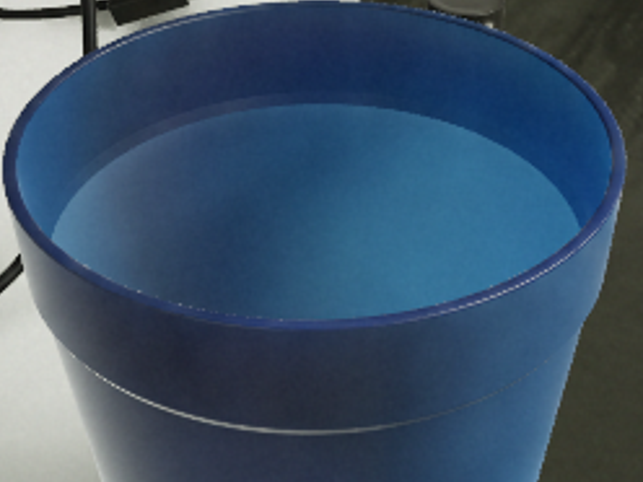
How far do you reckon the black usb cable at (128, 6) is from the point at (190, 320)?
It's about 24.0 centimetres.
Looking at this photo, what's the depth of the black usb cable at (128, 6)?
The black usb cable at (128, 6) sits about 37.3 centimetres away.
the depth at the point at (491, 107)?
Somewhere near 20.1 centimetres.
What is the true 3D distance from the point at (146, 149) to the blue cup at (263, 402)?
6.3 centimetres
